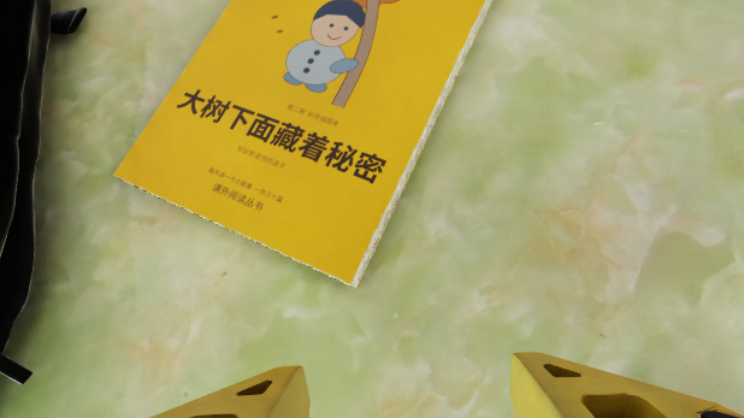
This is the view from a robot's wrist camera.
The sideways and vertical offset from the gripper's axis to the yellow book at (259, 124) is 72 millimeters left and 26 millimeters up.
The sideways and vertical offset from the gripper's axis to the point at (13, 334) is 196 millimeters left and 71 millimeters down.
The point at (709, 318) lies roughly 153 millimeters from the fingertips.
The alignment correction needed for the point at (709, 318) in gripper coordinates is 130 millimeters right and 40 millimeters down.
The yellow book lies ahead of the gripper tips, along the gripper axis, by 144 millimeters.
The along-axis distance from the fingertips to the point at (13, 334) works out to 98 millimeters.
